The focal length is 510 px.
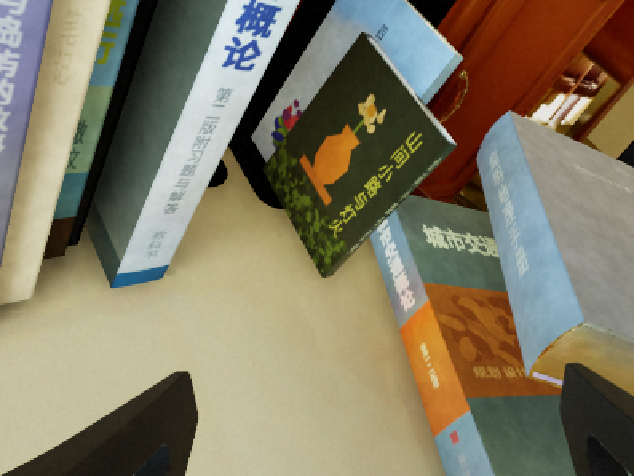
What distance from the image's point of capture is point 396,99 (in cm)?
29.3

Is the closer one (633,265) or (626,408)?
(626,408)

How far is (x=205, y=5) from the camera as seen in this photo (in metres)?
0.178

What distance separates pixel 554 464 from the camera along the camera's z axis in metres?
0.276

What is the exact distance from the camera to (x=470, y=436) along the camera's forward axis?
27.4 cm

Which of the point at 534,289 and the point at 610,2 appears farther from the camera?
the point at 610,2

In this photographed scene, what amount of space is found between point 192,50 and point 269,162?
0.628 ft

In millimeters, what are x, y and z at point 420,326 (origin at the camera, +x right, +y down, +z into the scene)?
(68, 56, 326)

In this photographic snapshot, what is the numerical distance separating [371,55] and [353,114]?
0.038 meters

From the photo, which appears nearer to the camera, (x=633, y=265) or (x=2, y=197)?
(x=2, y=197)

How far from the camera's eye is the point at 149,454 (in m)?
0.099

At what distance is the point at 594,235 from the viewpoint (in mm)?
257

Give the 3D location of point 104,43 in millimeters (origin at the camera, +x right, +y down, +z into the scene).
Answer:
(-74, -70, 189)

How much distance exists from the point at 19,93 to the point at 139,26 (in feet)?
0.208

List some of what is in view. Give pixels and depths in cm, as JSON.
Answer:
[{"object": "small dark green book", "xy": [369, 171], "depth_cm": 31.0}, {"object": "thick grey blue book", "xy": [633, 305], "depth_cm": 22.3}]

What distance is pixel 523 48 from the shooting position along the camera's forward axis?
0.818m

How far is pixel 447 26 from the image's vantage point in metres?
0.669

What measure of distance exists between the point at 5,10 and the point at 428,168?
0.670ft
